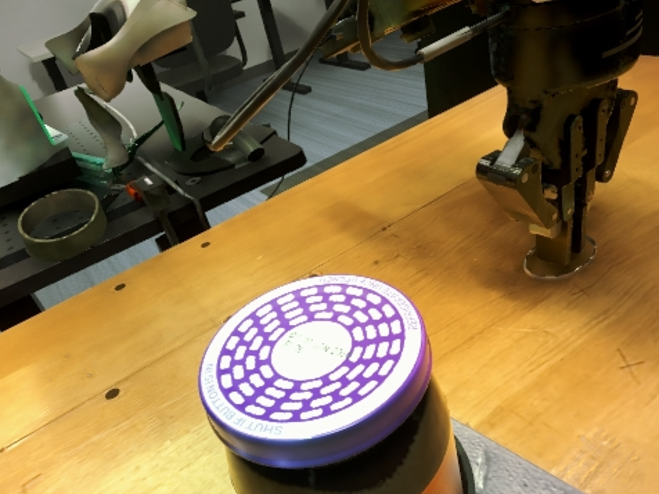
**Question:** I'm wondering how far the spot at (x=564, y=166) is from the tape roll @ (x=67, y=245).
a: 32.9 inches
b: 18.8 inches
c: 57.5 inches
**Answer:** b

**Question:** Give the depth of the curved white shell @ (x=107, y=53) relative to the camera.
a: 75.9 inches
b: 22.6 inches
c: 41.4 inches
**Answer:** b

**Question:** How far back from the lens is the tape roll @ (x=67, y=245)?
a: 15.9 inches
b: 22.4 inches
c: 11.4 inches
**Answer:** b

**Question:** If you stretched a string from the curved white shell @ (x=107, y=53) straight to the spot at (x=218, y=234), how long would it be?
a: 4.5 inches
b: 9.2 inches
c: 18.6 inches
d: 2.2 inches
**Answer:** b

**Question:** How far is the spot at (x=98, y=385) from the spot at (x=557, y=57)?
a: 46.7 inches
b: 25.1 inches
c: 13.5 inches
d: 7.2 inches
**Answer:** c

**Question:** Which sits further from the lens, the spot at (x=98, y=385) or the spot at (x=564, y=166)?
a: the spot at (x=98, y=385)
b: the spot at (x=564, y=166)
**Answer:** a

